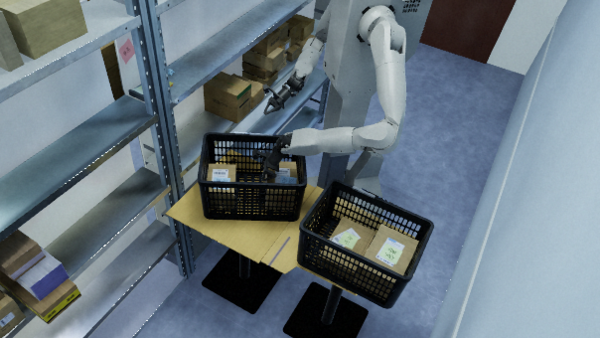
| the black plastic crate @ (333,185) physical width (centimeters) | 48 |
